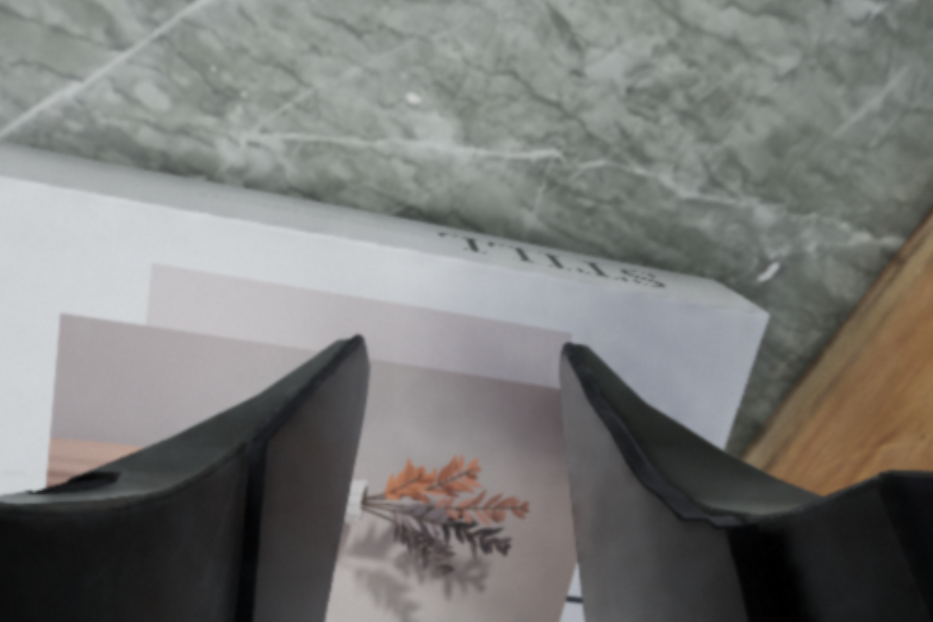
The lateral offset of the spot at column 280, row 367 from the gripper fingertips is 0.048 meters to the left.
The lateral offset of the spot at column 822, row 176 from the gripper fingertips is 0.114 meters to the right.
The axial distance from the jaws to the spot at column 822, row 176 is 0.092 meters.
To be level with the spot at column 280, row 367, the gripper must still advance 0.017 meters.
